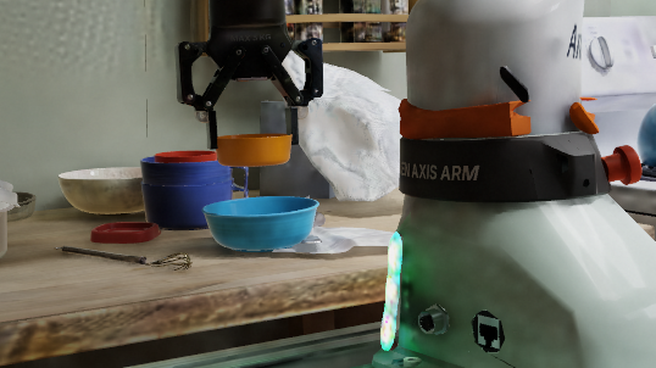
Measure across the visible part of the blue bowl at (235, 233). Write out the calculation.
Physical span ~ 10.3 cm
Opposite edges: (207, 224), (313, 224)
Span in the image = 313 - 207 = 106 px
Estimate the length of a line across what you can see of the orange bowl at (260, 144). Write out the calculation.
Physical span ~ 7.1 cm
Opposite edges: (216, 150), (289, 150)
Span in the image = 289 - 216 = 73 px
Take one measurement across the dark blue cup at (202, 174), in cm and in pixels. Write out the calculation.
Physical span ~ 12.2 cm
Opposite edges: (140, 166), (247, 181)
Span in the image = sqrt((247 - 140)**2 + (181 - 166)**2) = 108 px
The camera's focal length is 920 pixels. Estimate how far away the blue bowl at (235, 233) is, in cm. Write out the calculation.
Depth = focal length * physical span / span in the image = 920 * 10.3 / 106 = 89.4 cm
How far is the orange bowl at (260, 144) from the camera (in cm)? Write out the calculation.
Depth = focal length * physical span / span in the image = 920 * 7.1 / 73 = 89.5 cm
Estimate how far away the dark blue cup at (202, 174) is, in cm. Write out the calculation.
Depth = focal length * physical span / span in the image = 920 * 12.2 / 108 = 103.9 cm
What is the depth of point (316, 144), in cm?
116.0
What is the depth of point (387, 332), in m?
0.571
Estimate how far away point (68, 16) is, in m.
1.227
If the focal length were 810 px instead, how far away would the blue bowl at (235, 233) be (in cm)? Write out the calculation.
Depth = focal length * physical span / span in the image = 810 * 10.3 / 106 = 78.7 cm
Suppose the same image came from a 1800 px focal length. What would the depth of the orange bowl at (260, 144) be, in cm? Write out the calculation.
Depth = focal length * physical span / span in the image = 1800 * 7.1 / 73 = 175.1 cm
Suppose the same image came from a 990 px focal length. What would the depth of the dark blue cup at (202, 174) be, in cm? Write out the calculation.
Depth = focal length * physical span / span in the image = 990 * 12.2 / 108 = 111.8 cm
